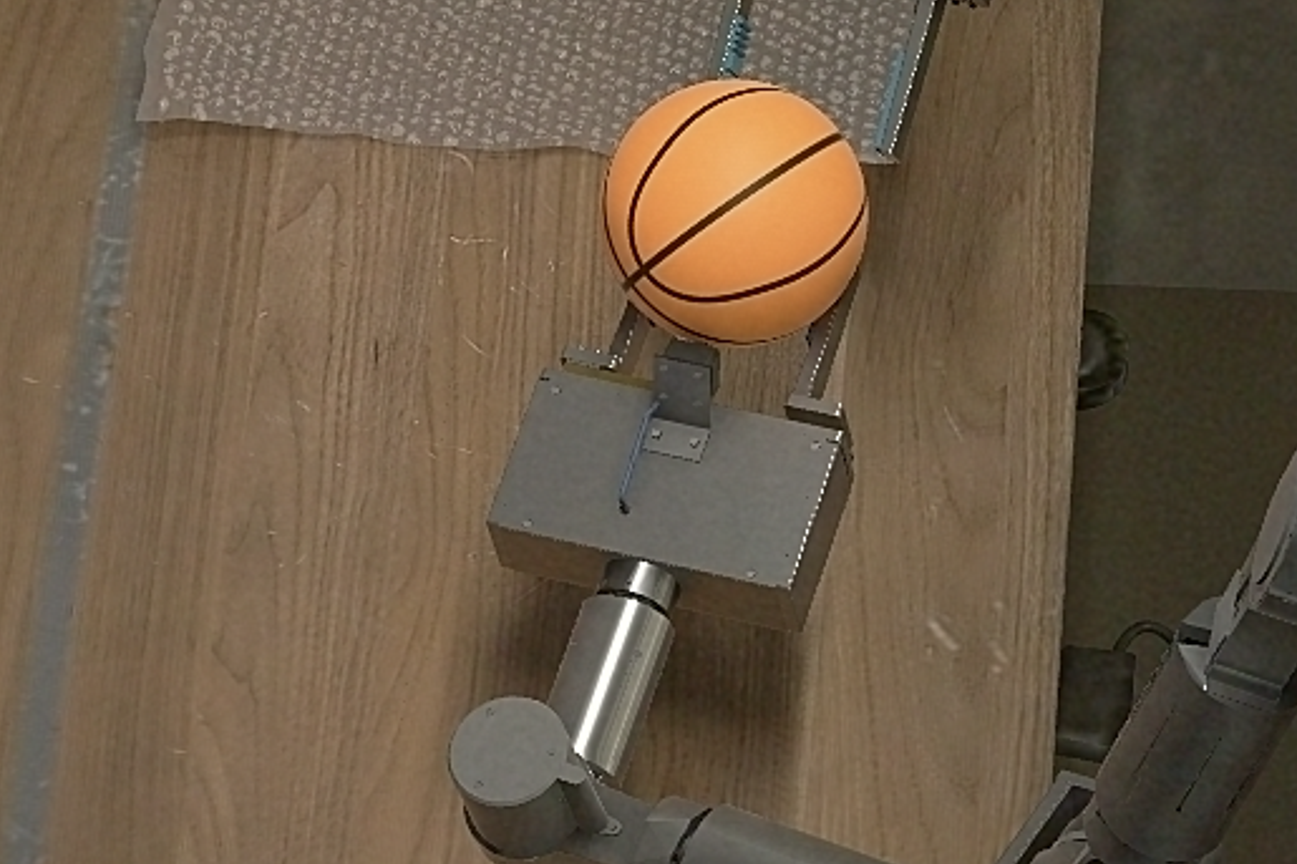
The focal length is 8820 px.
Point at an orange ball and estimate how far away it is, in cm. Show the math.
Position in the image: (756, 167)
Edge pixels: (599, 214), (868, 214)
Size in the image = 868 − 599 = 269 px
Actual size ≈ 12.0 cm
Depth = focal length × actual size ÷ size in the image = 8820 × 12.0 ÷ 269 = 393.5 cm
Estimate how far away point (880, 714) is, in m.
4.083
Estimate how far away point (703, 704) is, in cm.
409.5
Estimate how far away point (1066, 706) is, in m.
5.214
